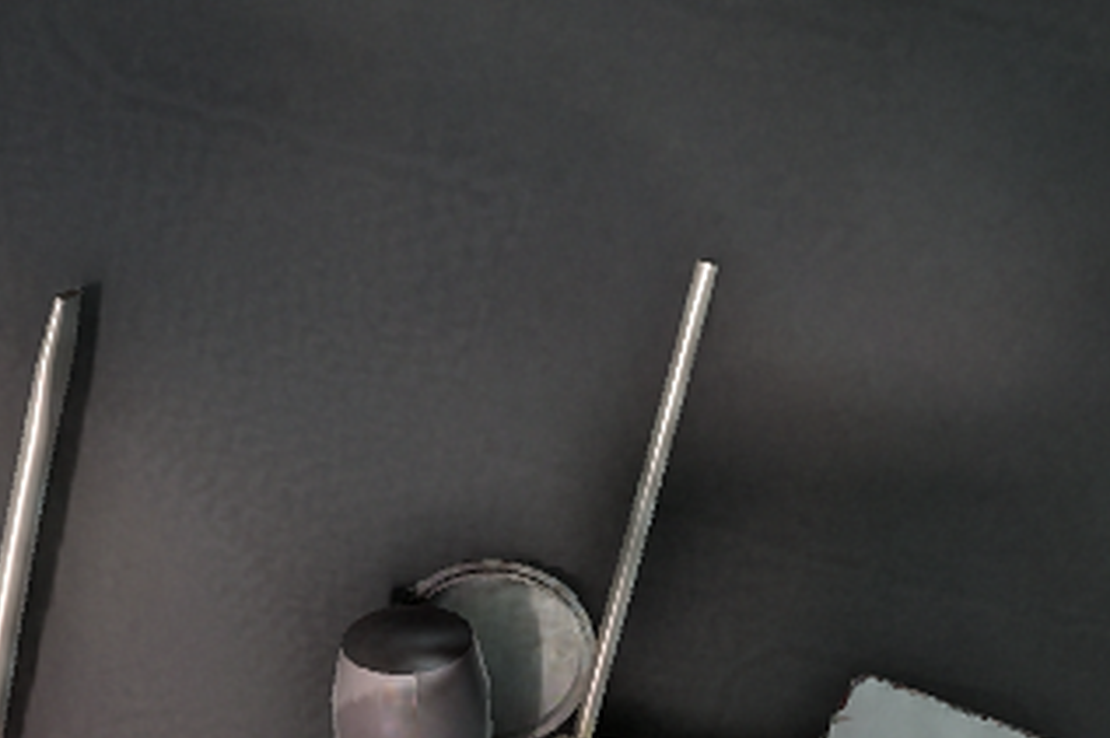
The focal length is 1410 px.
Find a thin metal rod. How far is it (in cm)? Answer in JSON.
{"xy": [625, 564], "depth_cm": 15.5}
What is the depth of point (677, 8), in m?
0.139
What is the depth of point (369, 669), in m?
0.142
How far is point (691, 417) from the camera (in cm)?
15.3
